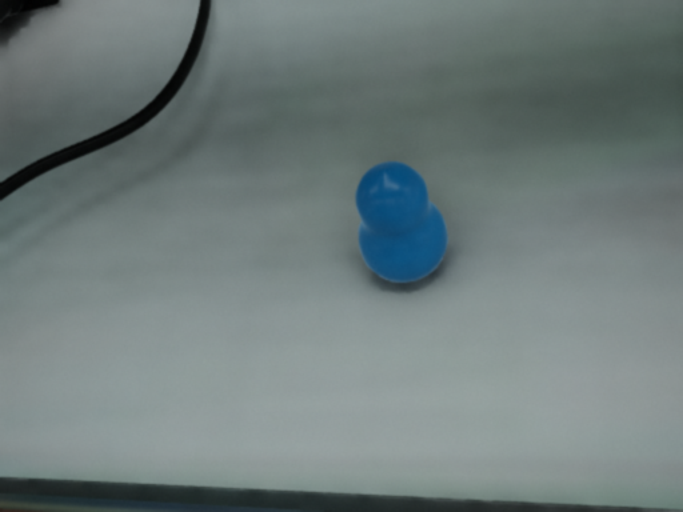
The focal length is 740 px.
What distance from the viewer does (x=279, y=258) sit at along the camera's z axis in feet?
0.74

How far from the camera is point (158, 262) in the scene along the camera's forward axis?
23.7 cm

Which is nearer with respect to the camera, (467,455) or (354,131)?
(467,455)

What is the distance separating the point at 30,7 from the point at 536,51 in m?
0.26

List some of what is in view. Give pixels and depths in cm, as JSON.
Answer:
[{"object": "small blue knob", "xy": [399, 211], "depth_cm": 18.4}]

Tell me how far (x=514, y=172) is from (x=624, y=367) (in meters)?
0.07

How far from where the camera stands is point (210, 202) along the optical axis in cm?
25.0

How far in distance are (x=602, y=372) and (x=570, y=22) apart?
0.14 m

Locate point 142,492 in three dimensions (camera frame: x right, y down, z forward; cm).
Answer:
(-5.2, 6.2, 19.3)

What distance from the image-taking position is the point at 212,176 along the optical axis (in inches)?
10.15

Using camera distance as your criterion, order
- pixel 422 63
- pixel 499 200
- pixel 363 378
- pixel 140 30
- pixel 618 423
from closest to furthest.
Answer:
pixel 618 423 → pixel 363 378 → pixel 499 200 → pixel 422 63 → pixel 140 30

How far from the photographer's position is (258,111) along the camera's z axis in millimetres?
276

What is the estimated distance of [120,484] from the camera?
190 millimetres

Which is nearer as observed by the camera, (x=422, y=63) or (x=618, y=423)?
(x=618, y=423)

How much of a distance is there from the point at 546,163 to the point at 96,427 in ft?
0.49

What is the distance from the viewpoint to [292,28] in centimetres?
30.6

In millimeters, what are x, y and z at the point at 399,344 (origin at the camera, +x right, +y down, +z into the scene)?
(15, 23, 194)

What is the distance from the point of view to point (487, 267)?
0.20 m
